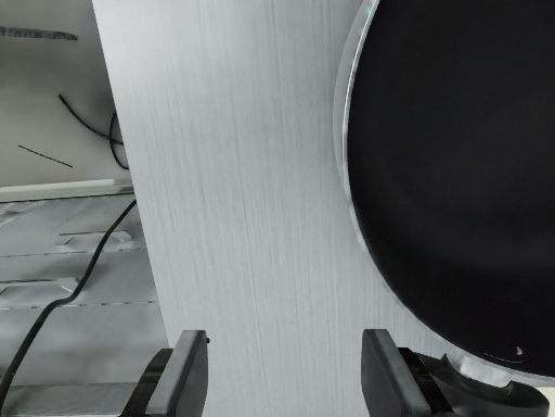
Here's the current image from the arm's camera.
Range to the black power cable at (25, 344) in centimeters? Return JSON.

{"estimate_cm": 40.5}

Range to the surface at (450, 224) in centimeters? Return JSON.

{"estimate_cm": 27.1}

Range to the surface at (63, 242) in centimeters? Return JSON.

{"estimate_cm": 82.1}

